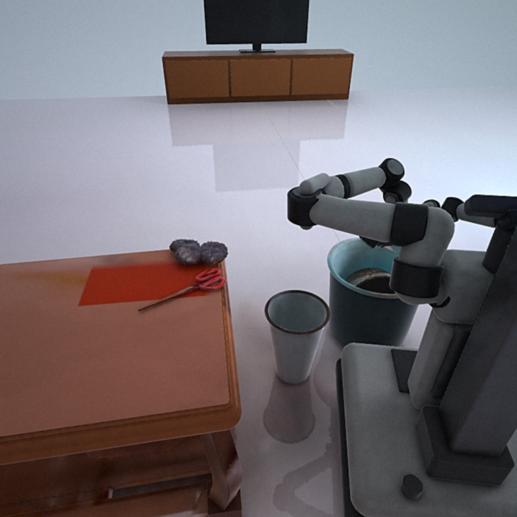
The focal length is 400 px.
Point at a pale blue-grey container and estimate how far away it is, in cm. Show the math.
Pixel: (308, 312)
Edge pixels: (276, 369), (305, 290)
Apparent span = √((305 - 276)² + (369 - 290)²) = 84 px
True span ≈ 27.9 cm
Distance from the camera = focal length · true span / apparent span = 400 · 27.9 / 84 = 132.9 cm
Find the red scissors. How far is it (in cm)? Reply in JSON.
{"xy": [165, 299], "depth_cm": 96.4}
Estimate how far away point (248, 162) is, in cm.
296.6
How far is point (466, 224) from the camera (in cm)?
219.4
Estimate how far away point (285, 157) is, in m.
3.06
